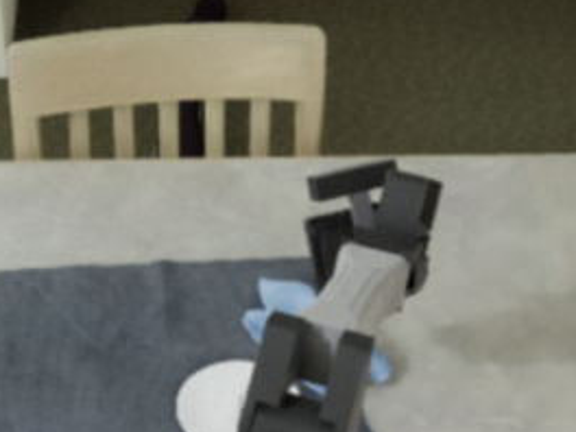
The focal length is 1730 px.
Query: So how far away from us is the wooden chair seen at (44, 77) in this picture?
Result: 2.25 m.
Query: Give the 3D distance separating the point at (188, 92) and the wooden chair seen at (44, 77).
Result: 0.19 m.
Query: How far from the camera would you say the dark placemat seen at (116, 367) is?
Result: 1.96 m.
